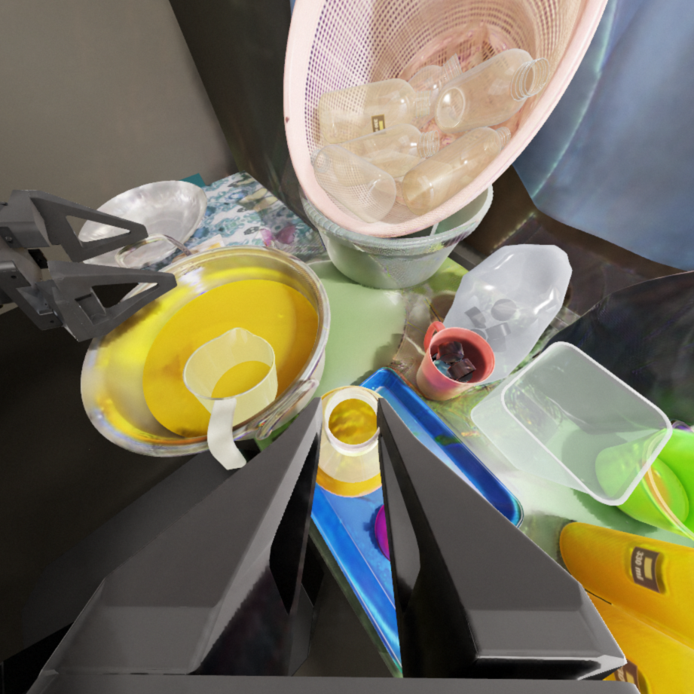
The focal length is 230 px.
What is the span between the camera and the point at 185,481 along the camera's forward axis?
783mm

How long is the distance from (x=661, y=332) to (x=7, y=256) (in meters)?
0.58

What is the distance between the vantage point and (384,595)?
0.26 m

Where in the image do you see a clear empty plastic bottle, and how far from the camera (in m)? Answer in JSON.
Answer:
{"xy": [350, 189], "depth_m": 0.285}

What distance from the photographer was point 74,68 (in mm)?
990

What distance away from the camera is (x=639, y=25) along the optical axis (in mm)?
206

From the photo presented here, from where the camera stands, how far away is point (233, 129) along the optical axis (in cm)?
128.6

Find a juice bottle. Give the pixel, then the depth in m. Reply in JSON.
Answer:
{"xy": [674, 576], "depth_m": 0.174}

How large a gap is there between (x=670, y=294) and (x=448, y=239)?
0.22 m

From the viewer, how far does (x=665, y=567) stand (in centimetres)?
18.0

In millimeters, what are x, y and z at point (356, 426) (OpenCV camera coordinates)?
(6, 44, 131)

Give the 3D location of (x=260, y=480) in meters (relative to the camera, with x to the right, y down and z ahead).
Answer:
(-0.019, 0.030, 0.055)

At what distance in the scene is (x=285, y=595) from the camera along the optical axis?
71 millimetres

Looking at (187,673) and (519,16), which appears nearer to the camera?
(187,673)

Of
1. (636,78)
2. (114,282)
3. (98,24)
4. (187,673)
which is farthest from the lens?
(98,24)

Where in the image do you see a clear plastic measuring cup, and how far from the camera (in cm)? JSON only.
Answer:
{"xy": [205, 363], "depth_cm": 27.8}

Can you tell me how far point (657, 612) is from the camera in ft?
0.60

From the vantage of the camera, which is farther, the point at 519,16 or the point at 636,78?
the point at 519,16

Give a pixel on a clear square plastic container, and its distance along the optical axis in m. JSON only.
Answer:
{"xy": [569, 418], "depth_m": 0.313}

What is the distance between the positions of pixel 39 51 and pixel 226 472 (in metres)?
1.85

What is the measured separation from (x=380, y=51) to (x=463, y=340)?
0.49 metres
